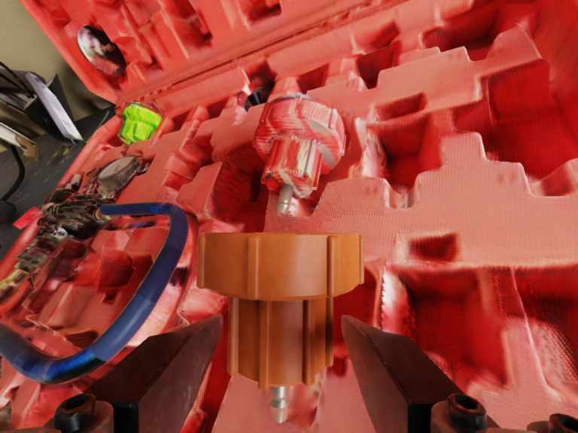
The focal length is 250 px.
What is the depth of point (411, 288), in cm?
14.0
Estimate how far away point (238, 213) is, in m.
0.234
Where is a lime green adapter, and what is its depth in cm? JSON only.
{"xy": [143, 119], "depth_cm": 35.7}
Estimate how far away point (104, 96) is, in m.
0.410
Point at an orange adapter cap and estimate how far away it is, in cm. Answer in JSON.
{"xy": [286, 326], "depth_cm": 8.2}
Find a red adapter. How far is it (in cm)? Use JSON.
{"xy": [291, 142], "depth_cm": 16.3}
